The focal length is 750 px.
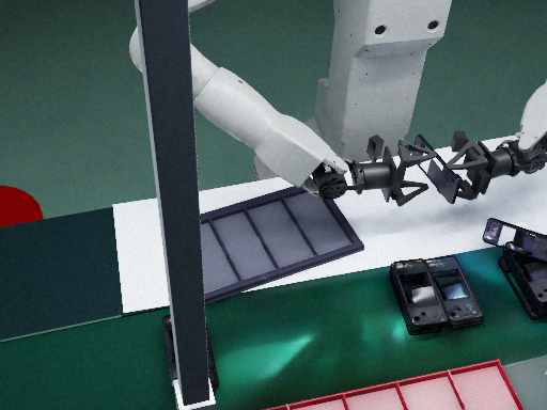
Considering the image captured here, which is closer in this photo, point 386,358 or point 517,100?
point 386,358

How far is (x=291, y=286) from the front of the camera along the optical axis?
5.117 feet

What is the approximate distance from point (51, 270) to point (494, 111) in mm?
2165

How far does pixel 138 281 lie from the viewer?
5.080 ft

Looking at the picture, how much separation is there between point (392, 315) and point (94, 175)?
1604mm

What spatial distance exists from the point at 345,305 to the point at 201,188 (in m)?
1.334

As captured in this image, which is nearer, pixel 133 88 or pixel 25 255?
pixel 25 255

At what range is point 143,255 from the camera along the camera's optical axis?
5.232 ft

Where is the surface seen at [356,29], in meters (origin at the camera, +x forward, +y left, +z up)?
(1.649, -0.183, 0.388)

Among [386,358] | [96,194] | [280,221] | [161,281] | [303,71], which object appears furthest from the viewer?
[303,71]

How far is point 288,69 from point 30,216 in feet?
5.121

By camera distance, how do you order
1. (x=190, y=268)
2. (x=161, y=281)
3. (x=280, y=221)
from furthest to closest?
1. (x=280, y=221)
2. (x=161, y=281)
3. (x=190, y=268)

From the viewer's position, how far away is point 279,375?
141.8cm

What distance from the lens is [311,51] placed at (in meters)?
3.371

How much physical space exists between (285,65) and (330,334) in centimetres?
201.2

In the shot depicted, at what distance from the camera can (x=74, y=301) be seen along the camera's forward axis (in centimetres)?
150.9

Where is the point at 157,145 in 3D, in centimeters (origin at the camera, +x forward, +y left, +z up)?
(70.9, 11.0, 5.6)

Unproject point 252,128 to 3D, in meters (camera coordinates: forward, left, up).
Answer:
(1.478, 0.041, 0.151)

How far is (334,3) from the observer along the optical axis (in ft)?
5.852

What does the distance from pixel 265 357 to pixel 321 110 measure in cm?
99.6

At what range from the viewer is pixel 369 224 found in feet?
5.504

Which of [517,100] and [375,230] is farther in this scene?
[517,100]

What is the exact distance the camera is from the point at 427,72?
3.301 meters
